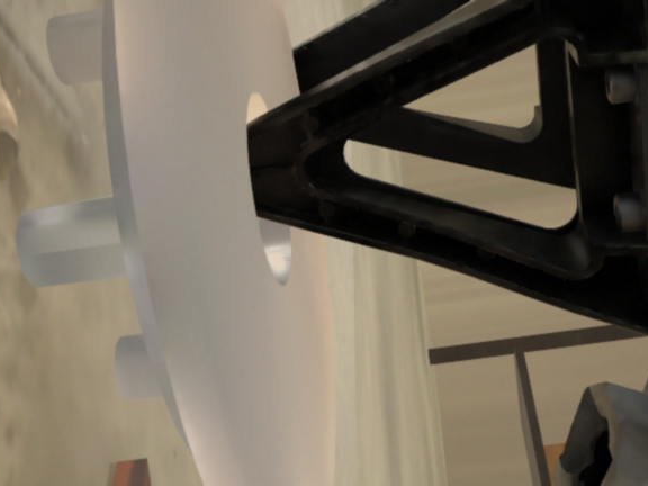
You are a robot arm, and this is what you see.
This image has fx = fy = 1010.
From the lens, the open end spanner located at (1, 111) is about 12.4 in away.
In camera coordinates, pixel (309, 102) has a depth of 6.5 in.
The distance between the lens and pixel (262, 37) is 7.1 in.
Between pixel (151, 144) and pixel (566, 107), the one that lies farther from the camera is pixel (566, 107).
From where the picture was taken, pixel (600, 458) is about 9.1 in away.
Comparing pixel (577, 453) and pixel (217, 162), the more distant object is pixel (577, 453).
The 3D distance between the open end spanner located at (1, 111) and pixel (217, 162) comes to 8.1 in.
